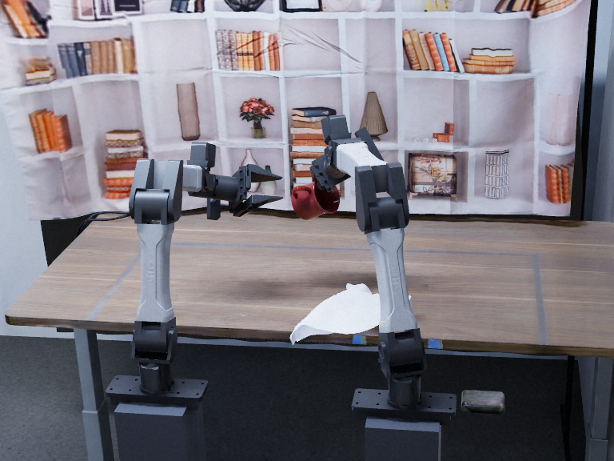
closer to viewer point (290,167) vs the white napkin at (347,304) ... The white napkin at (347,304)
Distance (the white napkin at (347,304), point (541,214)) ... 2.4 ft
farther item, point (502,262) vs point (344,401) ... Point (344,401)
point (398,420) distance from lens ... 6.6 ft
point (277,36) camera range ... 9.2 ft
